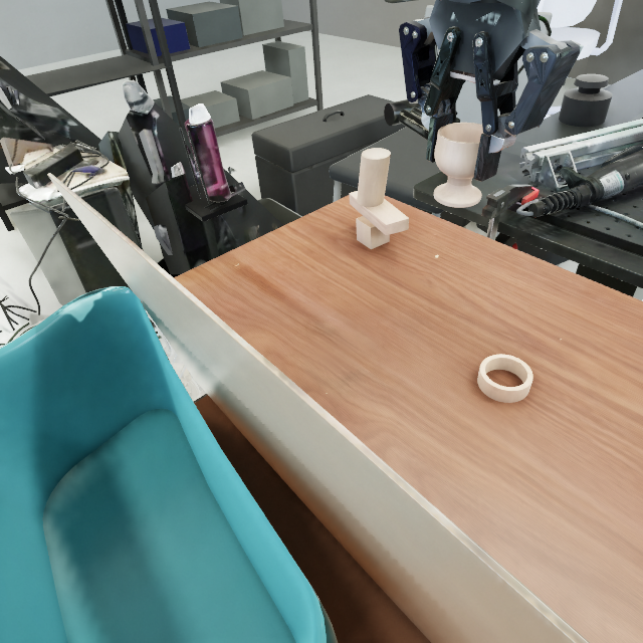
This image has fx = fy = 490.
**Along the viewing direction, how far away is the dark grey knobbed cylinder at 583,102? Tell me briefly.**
871 mm.

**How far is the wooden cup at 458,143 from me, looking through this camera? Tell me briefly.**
383 mm.

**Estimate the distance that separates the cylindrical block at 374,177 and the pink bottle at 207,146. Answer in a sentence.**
It's about 869 mm.

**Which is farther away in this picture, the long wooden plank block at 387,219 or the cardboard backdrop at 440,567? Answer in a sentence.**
That would be the long wooden plank block.

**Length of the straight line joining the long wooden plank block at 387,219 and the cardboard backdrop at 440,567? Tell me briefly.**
Close to 398 mm.

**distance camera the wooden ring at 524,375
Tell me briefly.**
Approximately 397 mm.

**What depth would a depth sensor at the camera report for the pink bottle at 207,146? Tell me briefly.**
Depth: 1265 mm.

